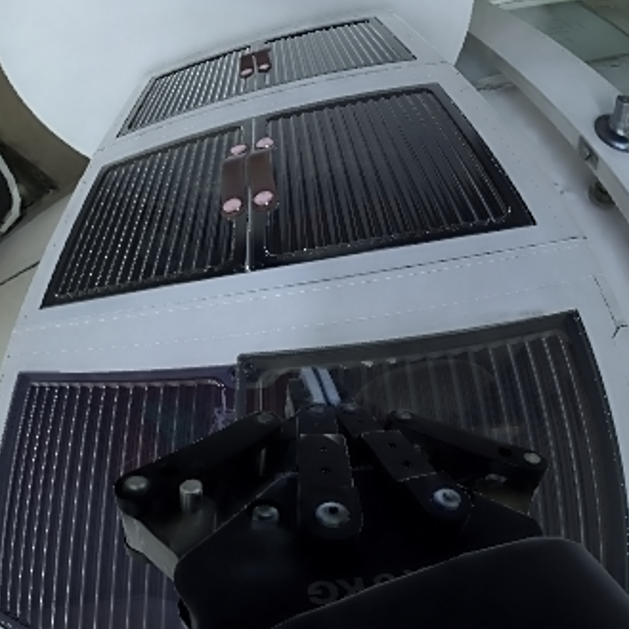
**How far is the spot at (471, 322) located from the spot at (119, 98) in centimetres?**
~71.9 cm.

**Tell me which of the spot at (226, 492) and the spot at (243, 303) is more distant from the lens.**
The spot at (243, 303).

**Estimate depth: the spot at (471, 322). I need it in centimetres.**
~18.7 cm.

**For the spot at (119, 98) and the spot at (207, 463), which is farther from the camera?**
The spot at (119, 98).

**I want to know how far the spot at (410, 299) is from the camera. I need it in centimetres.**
~20.1 cm.

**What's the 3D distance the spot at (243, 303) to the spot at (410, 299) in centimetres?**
~9.8 cm.

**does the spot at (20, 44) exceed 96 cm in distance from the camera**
No.

